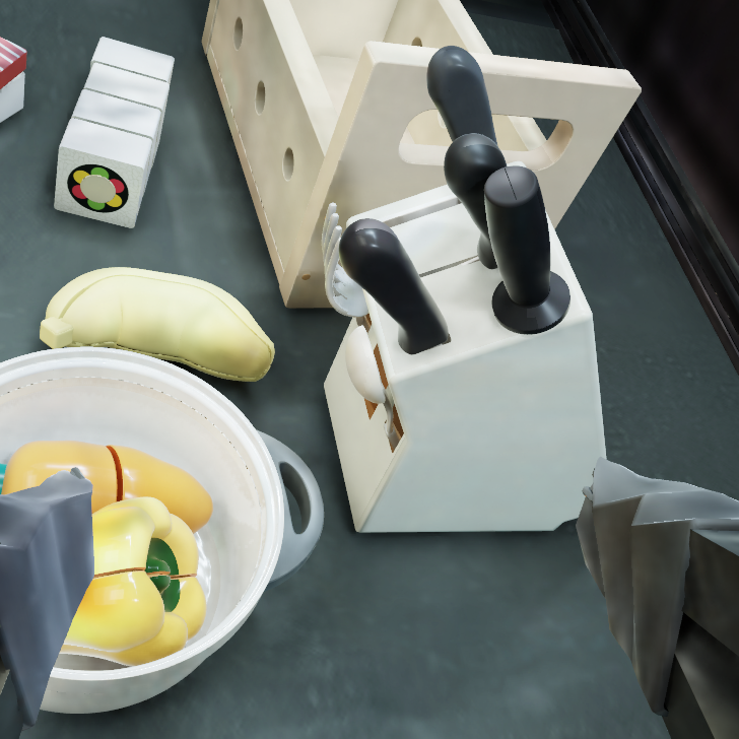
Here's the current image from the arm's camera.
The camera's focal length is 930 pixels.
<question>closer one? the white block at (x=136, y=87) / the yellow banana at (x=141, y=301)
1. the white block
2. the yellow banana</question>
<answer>2.</answer>
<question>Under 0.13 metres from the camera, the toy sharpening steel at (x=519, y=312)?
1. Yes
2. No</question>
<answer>2.</answer>
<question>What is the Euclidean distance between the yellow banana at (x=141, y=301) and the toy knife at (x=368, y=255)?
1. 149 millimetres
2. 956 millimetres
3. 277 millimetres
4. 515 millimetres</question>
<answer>1.</answer>
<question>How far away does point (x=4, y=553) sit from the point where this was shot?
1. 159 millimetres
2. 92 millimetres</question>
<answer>2.</answer>
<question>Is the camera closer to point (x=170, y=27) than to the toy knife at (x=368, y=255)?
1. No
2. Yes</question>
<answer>1.</answer>
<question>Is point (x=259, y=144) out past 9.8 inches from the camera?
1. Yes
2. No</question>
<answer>1.</answer>
